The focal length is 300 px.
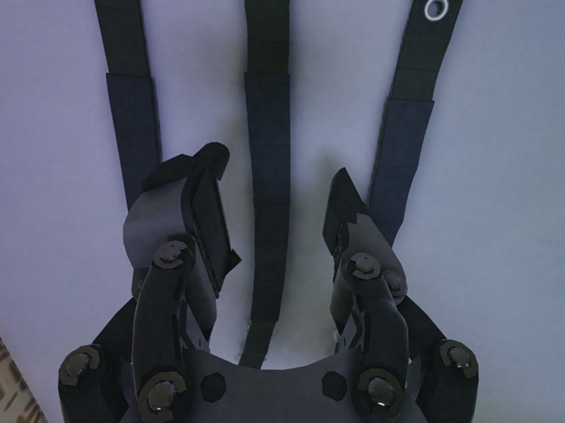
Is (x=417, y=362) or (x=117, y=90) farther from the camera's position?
(x=117, y=90)

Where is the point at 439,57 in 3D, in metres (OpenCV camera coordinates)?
(0.070, -0.069, 0.134)

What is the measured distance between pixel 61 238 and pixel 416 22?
0.778 feet

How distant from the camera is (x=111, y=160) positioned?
169 millimetres

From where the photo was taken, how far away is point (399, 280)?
9.0cm

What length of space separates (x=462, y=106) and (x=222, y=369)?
0.162m

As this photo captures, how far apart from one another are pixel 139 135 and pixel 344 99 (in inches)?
4.17

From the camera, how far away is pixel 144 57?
0.451 ft

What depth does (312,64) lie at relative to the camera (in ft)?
0.468

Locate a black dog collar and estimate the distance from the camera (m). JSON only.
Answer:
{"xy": [270, 148], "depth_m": 0.155}

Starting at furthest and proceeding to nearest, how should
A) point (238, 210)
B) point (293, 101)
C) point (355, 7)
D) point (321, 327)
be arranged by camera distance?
point (321, 327) → point (238, 210) → point (293, 101) → point (355, 7)

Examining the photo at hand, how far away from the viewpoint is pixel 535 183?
0.582 ft

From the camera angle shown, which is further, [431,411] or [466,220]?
[466,220]

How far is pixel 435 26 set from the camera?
0.128 metres

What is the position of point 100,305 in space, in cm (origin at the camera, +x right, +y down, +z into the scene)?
(-14.2, 7.4, 23.5)

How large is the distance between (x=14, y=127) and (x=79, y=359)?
150 millimetres

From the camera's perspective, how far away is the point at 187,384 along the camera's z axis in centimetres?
6.1

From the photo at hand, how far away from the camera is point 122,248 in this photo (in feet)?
0.669
